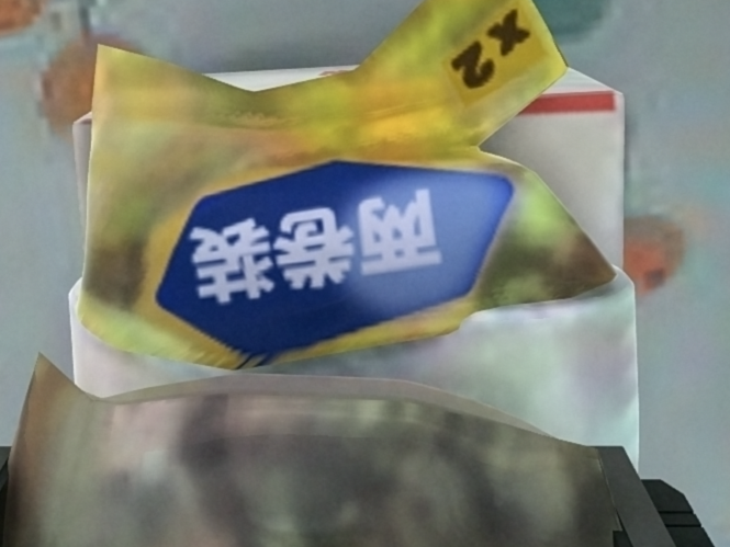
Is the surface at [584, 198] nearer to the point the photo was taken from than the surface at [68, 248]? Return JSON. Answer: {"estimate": true}
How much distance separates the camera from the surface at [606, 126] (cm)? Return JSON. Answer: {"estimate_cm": 24.7}
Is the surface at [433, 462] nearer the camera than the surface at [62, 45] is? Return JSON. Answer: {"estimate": true}
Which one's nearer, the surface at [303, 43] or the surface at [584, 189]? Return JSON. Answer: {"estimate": "surface at [584, 189]"}
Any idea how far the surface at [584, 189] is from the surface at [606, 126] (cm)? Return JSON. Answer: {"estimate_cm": 1.2}
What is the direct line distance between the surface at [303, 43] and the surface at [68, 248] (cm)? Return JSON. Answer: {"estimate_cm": 7.8}
